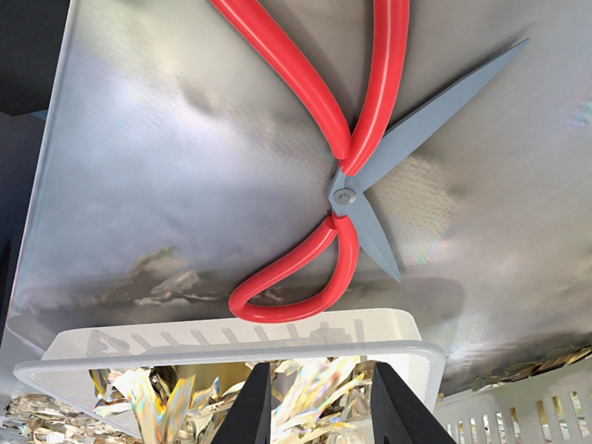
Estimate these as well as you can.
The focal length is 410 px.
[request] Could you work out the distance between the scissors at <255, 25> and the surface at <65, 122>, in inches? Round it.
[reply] 3 inches.
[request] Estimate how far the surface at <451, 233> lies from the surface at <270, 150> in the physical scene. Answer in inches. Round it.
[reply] 4 inches.
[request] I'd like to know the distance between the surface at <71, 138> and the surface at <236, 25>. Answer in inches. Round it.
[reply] 3 inches.
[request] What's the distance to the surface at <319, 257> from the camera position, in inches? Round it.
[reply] 8 inches.
